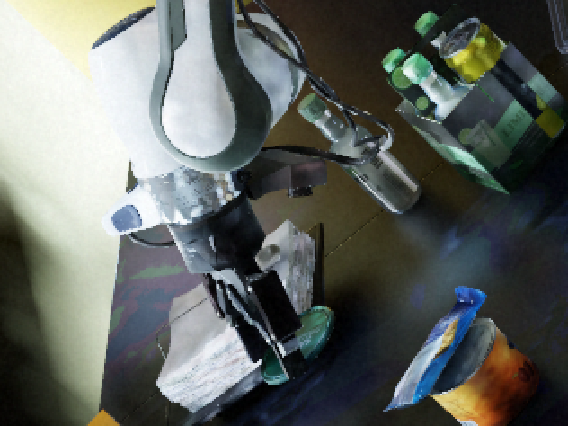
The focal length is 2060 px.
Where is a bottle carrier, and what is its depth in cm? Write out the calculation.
Pixel: (464, 141)
Edge pixels: (414, 44), (540, 158)
Size in the image = √((540 - 414)² + (158 - 44)²) = 170 px
True size ≈ 17.2 cm
Distance = focal length · true size / size in the image = 2060 · 17.2 / 170 = 208.4 cm
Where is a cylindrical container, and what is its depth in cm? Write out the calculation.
Pixel: (504, 371)
Edge pixels: (453, 416), (515, 346)
Size in the image = √((515 - 453)² + (416 - 346)²) = 94 px
True size ≈ 8.2 cm
Distance = focal length · true size / size in the image = 2060 · 8.2 / 94 = 179.7 cm
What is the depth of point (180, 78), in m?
1.660
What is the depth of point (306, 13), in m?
2.925
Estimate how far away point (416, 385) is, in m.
1.786
